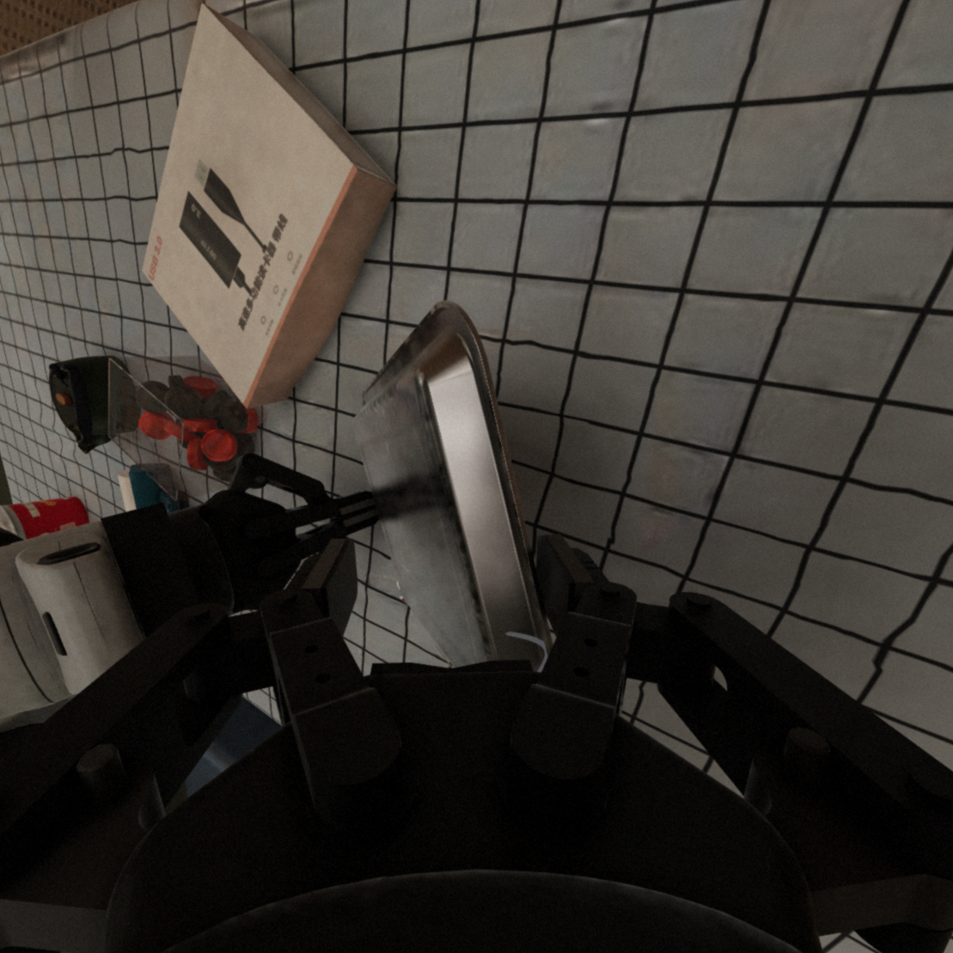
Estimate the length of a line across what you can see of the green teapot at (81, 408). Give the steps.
True size: about 11.2 cm
Edges: (81, 357), (81, 450)
Size in pixels = 450 - 357 = 93 px
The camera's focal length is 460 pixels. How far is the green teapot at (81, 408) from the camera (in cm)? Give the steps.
Depth = focal length * true size / size in pixels = 460 * 11.2 / 93 = 55.4 cm
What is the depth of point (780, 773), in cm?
7.1
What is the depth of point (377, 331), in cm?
34.0
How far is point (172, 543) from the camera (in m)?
0.219
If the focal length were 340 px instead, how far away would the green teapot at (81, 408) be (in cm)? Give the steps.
Depth = focal length * true size / size in pixels = 340 * 11.2 / 93 = 40.9 cm
